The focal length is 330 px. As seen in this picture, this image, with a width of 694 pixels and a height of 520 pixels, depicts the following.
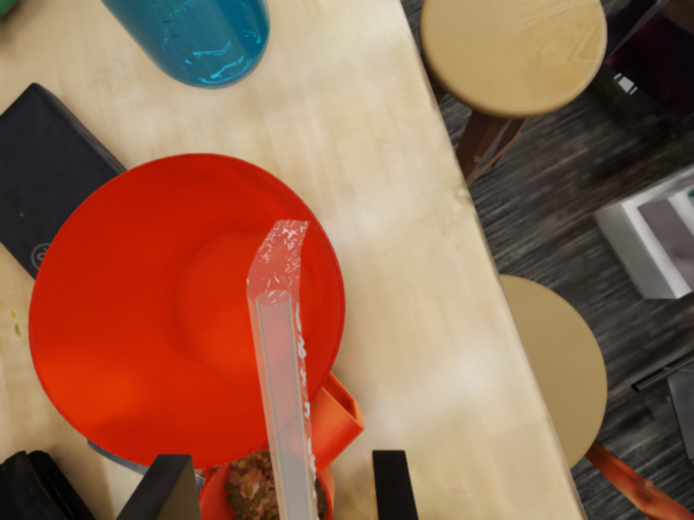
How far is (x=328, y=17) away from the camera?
0.829 ft

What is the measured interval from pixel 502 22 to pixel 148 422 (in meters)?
0.77

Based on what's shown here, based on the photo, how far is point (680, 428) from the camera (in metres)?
0.98

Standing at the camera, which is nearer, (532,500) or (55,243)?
(55,243)

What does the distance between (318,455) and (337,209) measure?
0.494ft

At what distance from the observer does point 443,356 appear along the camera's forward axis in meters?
0.22

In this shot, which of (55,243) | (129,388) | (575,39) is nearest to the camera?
(55,243)

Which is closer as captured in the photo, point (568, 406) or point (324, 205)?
point (324, 205)

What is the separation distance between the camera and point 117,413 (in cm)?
16.0

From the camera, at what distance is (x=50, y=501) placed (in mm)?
182

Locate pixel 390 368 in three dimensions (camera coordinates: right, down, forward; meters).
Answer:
(0.029, 0.073, 0.223)

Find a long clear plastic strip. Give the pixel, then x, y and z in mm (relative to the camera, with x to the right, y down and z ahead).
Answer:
(274, 295), at (-24, 12, 108)

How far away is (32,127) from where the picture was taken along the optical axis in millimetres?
226

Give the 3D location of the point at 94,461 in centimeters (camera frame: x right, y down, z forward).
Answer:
(-16.6, 13.2, 21.9)

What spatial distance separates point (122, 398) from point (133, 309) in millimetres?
53

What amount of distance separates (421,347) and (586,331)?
459 millimetres

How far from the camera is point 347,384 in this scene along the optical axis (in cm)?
22.3

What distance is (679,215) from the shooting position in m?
0.96
